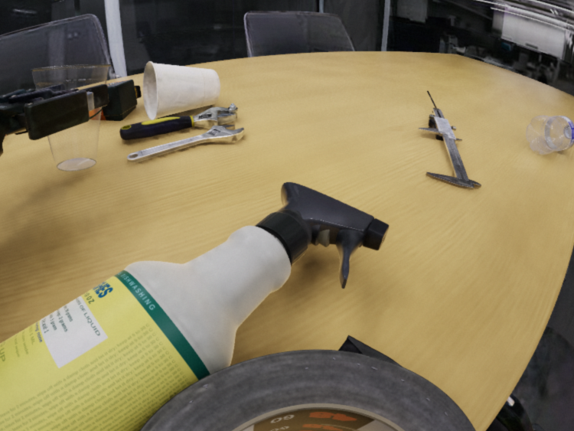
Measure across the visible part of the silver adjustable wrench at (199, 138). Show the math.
Physical size ≈ 14.2 cm
Edge pixels: (131, 153), (243, 129)
Apparent size = √((243 − 131)² + (153 − 129)²) = 115 px
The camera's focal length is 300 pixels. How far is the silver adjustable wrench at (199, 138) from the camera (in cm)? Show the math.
Distance = focal length × physical size ÷ apparent size = 300 × 14.2 ÷ 115 = 37.0 cm
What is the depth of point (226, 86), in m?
0.605
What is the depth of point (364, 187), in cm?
28.4
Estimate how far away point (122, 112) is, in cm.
44.7
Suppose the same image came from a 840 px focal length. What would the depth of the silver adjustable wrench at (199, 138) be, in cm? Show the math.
Distance = focal length × physical size ÷ apparent size = 840 × 14.2 ÷ 115 = 103.7 cm
